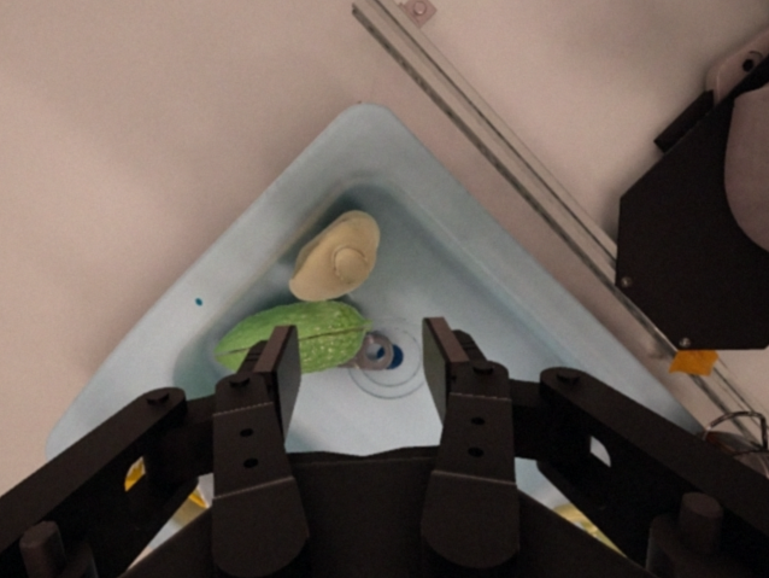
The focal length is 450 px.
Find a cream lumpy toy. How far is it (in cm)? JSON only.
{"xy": [317, 280], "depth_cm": 21.6}
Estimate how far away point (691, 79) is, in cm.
31.2
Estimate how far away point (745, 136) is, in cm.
28.6
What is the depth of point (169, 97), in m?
0.311
